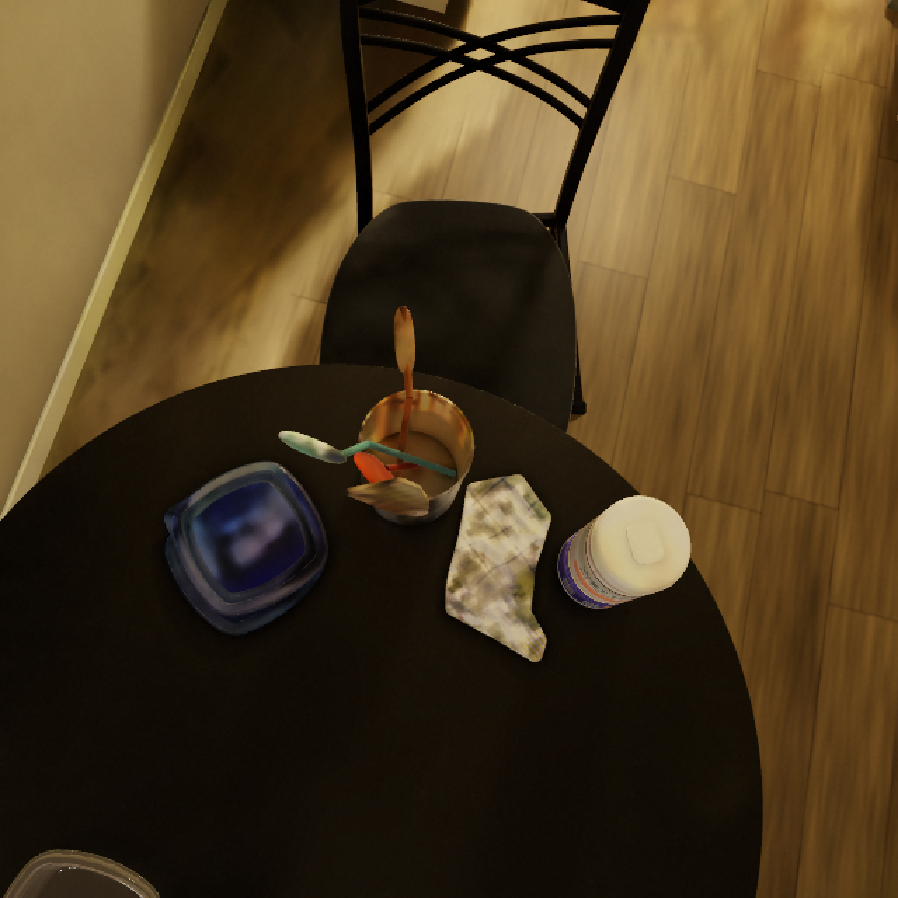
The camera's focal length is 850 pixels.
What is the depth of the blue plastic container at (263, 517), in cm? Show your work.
Real size ≈ 17.7 cm
Edge pixels: (183, 571), (314, 505)
Apparent size = sqrt((314 - 183)^2 + (571 - 505)^2) = 147 px
Distance = focal length * real size / apparent size = 850 * 17.7 / 147 = 102.3 cm
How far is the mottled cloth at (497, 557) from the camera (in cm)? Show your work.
Real size ≈ 20.7 cm
Edge pixels: (495, 638), (500, 477)
Apparent size = sqrt((500 - 495)^2 + (638 - 477)^2) = 161 px
Distance = focal length * real size / apparent size = 850 * 20.7 / 161 = 109.3 cm
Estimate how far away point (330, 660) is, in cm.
106.2
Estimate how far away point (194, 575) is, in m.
1.044
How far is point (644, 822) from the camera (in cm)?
104.5
